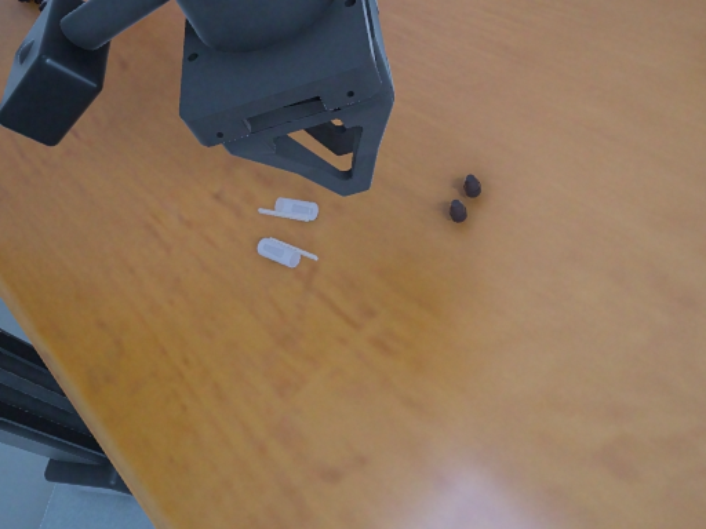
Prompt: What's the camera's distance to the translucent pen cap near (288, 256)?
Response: Approximately 13 in.

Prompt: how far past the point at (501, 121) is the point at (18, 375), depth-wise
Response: About 14 in further away.

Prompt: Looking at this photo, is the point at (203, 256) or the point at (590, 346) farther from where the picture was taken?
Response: The point at (203, 256), by depth.

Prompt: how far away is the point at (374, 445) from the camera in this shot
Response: The depth is 11 in.

